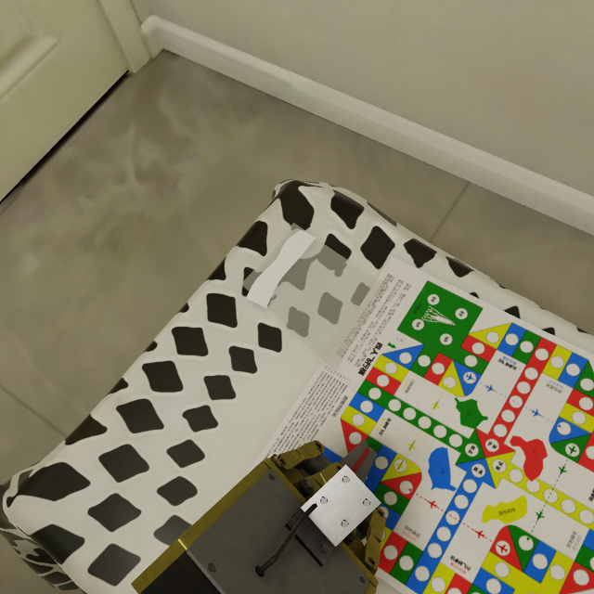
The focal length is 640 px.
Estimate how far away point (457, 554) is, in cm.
47.5
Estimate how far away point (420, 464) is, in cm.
50.7
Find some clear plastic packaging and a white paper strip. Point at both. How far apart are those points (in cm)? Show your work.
Clear plastic packaging: pixel (330, 301), depth ≈ 57.8 cm
White paper strip: pixel (302, 241), depth ≈ 60.2 cm
Gap in the image plane ≈ 6.1 cm
Depth gap = 60.2 − 57.8 = 2.4 cm
Total distance = √(gap in the image plane² + depth gap²) = √(6.1² + 2.4²) = 6.6 cm
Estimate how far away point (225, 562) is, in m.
0.286
